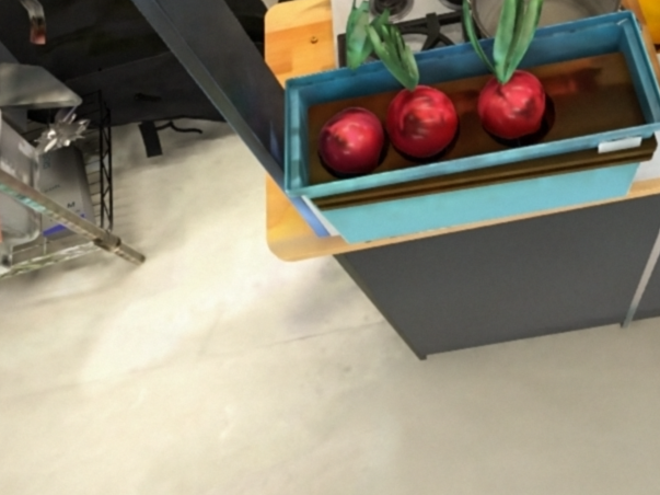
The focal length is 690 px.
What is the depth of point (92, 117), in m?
1.363
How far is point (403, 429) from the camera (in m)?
1.096
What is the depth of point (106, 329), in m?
1.259
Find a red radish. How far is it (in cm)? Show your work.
Pixel: (510, 118)
Edges: (503, 1), (504, 137)
Apparent span = sqrt((504 - 503)^2 + (137 - 1)^2) = 136 px
Real span: about 9.6 cm
Distance from the camera = focal length * real span / apparent span = 690 * 9.6 / 136 = 48.7 cm
